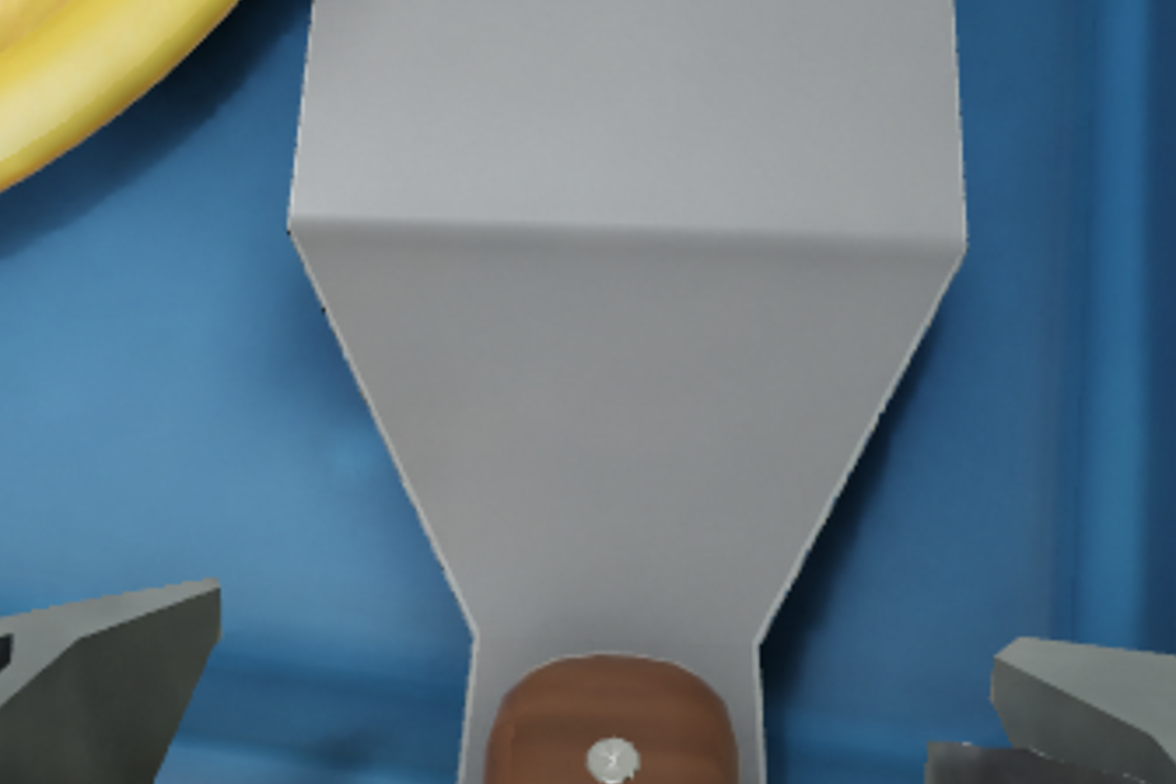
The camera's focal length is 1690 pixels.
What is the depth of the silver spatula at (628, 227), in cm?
18.9
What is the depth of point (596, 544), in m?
0.156
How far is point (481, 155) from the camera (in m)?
0.193
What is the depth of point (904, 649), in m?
0.171
